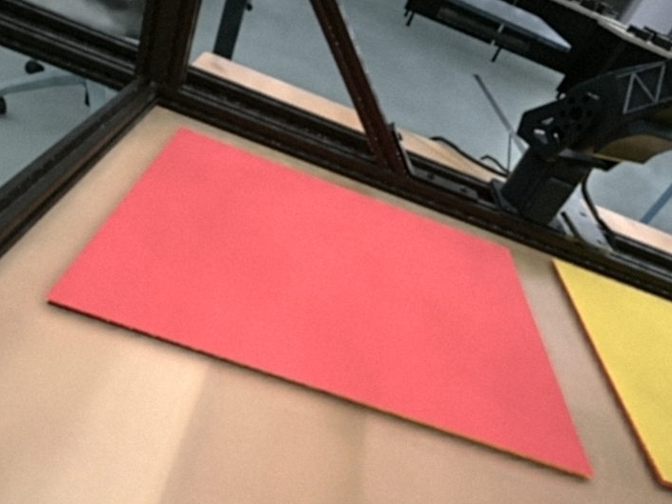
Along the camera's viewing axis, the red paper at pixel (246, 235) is 359mm out.
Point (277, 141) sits 487mm from the camera.
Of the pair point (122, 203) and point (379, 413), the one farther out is point (122, 203).
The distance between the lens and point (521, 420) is 319mm.
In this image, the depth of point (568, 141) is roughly 458mm.
